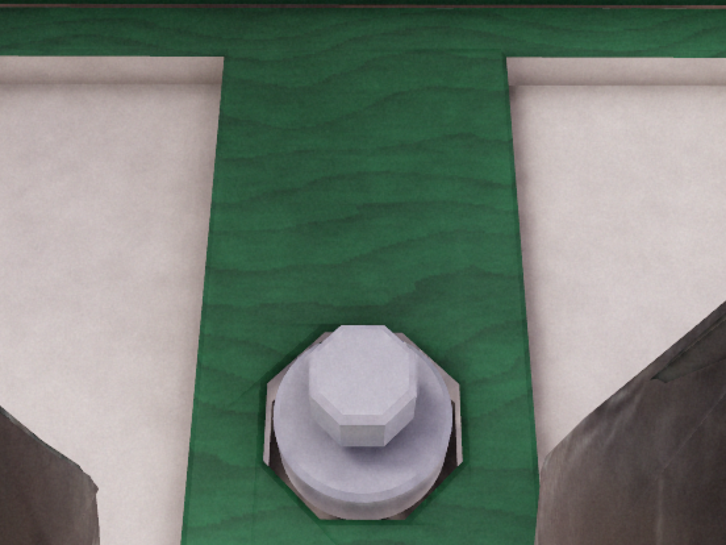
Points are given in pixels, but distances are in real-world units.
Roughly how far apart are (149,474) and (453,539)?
0.048 metres

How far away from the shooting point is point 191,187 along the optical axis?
17.5 centimetres

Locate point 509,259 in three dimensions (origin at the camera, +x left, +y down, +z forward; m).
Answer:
(-0.023, -0.002, 0.158)

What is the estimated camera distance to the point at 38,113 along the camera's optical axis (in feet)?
0.598

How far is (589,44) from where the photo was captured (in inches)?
7.01

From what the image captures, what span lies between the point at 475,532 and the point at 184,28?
103mm

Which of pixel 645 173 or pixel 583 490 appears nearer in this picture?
pixel 583 490

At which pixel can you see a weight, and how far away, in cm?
(354,462), 13.8 cm

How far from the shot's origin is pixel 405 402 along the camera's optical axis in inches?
5.00

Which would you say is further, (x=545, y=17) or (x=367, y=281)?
(x=545, y=17)

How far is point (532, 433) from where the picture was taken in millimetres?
144

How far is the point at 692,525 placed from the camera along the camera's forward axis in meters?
0.048

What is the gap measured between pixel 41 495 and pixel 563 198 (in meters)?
0.122

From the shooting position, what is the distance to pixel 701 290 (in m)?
0.165

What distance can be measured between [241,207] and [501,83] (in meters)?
0.051

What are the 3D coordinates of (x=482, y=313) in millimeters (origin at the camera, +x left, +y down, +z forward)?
(-19, 6, 153)

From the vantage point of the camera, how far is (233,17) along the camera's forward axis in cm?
18.1
